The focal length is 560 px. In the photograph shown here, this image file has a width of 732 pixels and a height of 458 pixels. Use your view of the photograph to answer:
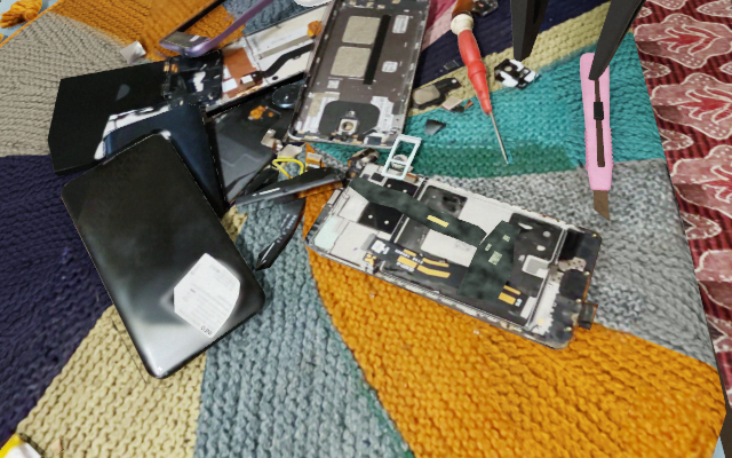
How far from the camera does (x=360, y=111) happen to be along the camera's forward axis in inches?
14.33

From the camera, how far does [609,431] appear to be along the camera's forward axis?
0.786 ft

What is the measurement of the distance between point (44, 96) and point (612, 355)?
0.423m

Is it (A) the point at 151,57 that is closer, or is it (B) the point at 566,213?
(B) the point at 566,213

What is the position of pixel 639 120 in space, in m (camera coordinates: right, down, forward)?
(0.164, -0.065, 0.334)

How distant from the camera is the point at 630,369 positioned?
0.253 meters

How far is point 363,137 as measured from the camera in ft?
1.155

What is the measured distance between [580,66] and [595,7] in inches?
2.87

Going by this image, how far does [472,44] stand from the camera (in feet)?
1.221

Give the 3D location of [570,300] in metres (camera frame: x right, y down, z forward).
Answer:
(0.100, 0.035, 0.272)

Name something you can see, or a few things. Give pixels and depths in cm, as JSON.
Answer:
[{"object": "dark phone housing", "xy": [365, 104], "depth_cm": 36.7}, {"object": "flat black panel", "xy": [69, 133], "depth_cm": 38.5}, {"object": "black glossy phone", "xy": [196, 260], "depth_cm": 30.5}, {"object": "black phone component", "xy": [492, 269], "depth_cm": 28.2}]

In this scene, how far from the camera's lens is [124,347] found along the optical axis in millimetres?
292

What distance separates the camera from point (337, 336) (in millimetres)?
280

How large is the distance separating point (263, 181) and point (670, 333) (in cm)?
23.5

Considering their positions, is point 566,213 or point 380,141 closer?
point 566,213

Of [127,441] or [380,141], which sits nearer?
[127,441]

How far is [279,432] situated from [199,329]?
0.067 m

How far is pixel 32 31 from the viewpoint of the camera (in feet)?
1.549
